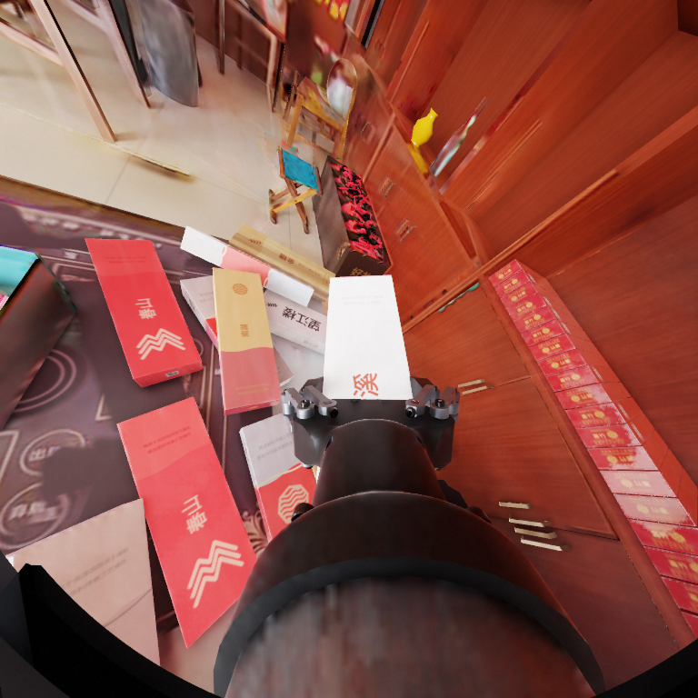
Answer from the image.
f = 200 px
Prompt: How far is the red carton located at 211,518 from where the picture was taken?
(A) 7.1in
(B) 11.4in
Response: (B)

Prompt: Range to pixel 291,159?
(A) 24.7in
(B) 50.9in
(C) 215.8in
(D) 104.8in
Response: (B)

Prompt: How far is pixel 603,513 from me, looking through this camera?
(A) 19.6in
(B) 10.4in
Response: (A)

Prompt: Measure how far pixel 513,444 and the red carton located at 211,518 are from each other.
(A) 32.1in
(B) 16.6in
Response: (A)

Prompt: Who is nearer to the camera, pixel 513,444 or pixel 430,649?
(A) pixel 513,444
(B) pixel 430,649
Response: (B)

